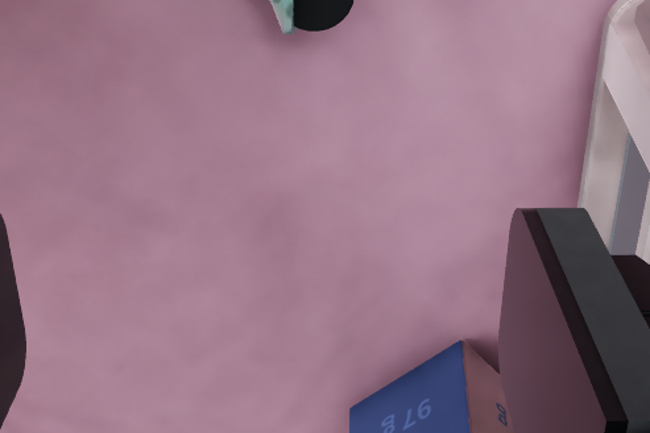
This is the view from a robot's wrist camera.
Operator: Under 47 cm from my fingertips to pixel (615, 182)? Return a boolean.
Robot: True
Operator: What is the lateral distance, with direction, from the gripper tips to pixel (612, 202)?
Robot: Right by 9.5 cm
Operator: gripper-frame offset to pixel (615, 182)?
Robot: Right by 9.5 cm; down by 7.3 cm; forward by 18.1 cm
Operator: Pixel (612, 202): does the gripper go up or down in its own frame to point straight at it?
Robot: Down
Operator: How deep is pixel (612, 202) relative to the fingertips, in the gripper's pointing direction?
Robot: 18.2 cm
